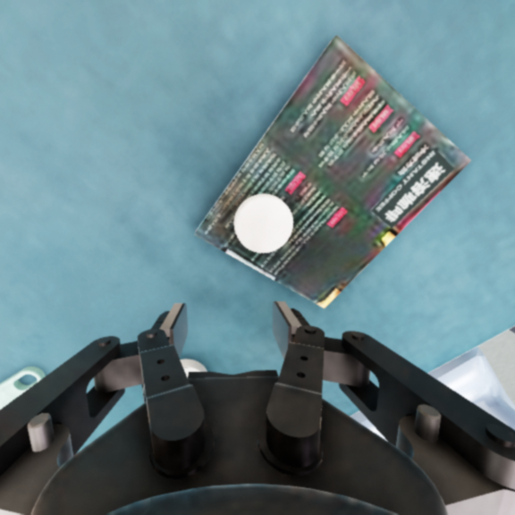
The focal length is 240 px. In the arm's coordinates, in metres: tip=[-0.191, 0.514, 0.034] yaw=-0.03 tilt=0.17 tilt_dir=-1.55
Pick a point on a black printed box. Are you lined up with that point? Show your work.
Black printed box: pixel (342, 206)
Where the gripper would land: (228, 283)
Gap right in the image ≈ 0.078 m
Gap up in the image ≈ 0.062 m
Image right, in the arm's axes = (cos(yaw), sin(yaw)) = (cos(-0.03), sin(-0.03)) = (1.000, -0.030)
Image up, in the arm's axes = (-sin(yaw), cos(yaw)) = (0.030, 1.000)
Move = gap right × image right + gap up × image up = 0.078 × (1.000, -0.030) + 0.062 × (0.030, 1.000) = (0.080, 0.060) m
Goal = tip + move = (-0.191, 0.514) + (0.080, 0.060) = (-0.111, 0.574) m
Length of the move = √(0.080² + 0.060²) = 0.100 m
Lined up (within 0.02 m)? 0.100 ≥ 0.02, so no
